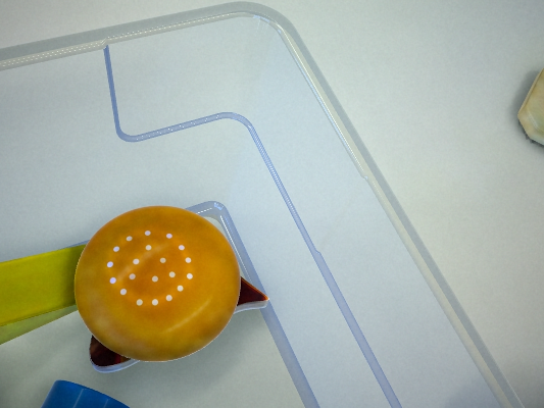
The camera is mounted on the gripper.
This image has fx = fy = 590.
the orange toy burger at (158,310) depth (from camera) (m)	0.242
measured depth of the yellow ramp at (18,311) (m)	0.242
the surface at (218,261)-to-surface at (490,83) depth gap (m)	0.125
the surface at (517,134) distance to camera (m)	0.366
